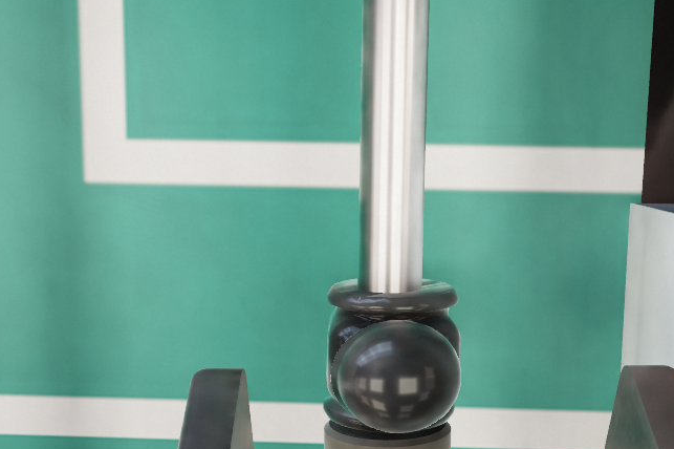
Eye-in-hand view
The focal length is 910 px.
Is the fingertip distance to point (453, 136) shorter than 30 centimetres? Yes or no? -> Yes.
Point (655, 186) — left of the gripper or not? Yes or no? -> No.
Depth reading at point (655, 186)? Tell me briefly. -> Around 29.2 centimetres.
